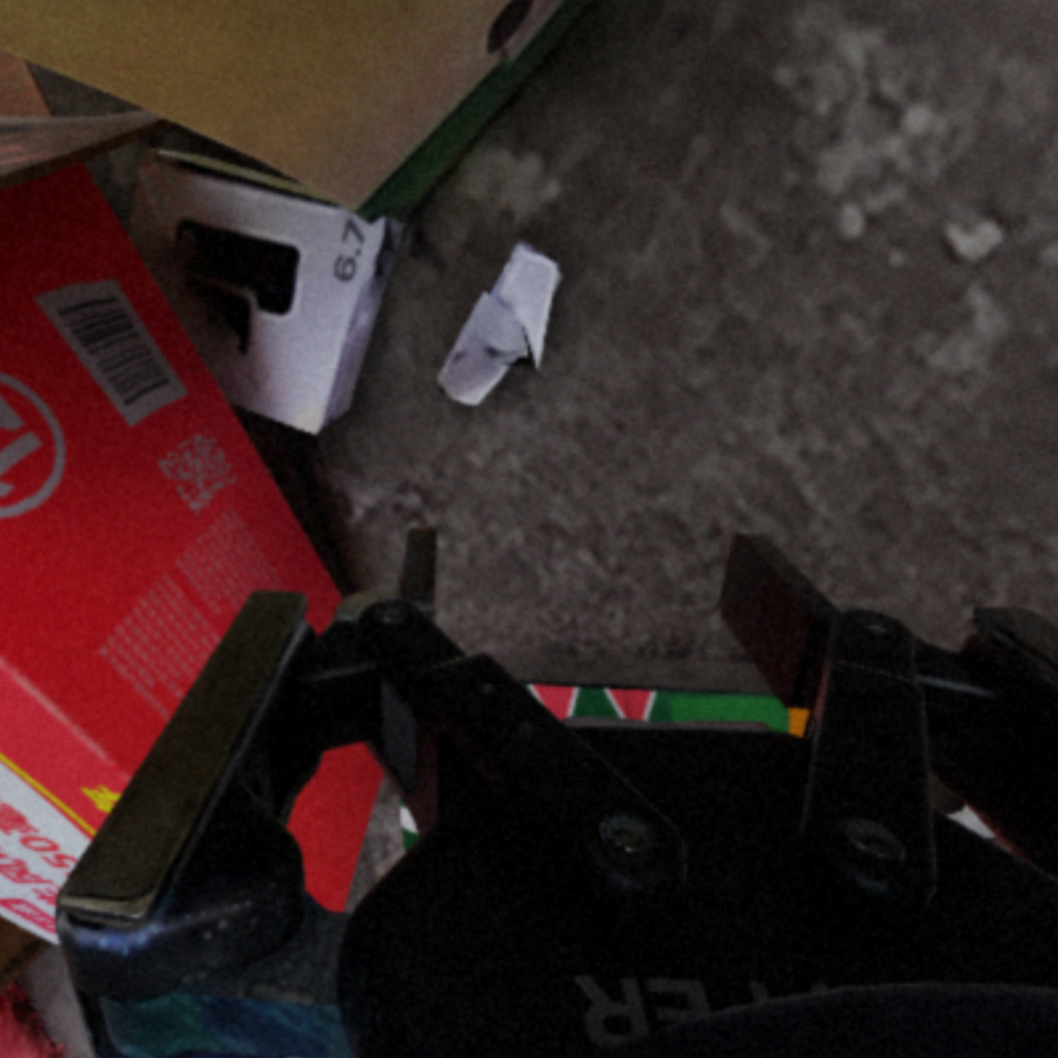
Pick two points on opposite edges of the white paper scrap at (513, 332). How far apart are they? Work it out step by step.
Actual size ≈ 3.7 cm
Edge pixels: (472, 311), (543, 349)
Size in the image = √((543 − 472)² + (349 − 311)²) = 81 px
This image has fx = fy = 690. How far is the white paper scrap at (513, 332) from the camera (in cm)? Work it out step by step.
Distance = focal length × actual size / size in the image = 690 × 3.7 / 81 = 31.5 cm
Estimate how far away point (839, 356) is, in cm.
30.8
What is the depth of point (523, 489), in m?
0.361
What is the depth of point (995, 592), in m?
0.308
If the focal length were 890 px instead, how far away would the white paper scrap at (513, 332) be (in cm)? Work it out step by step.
Distance = focal length × actual size / size in the image = 890 × 3.7 / 81 = 40.7 cm
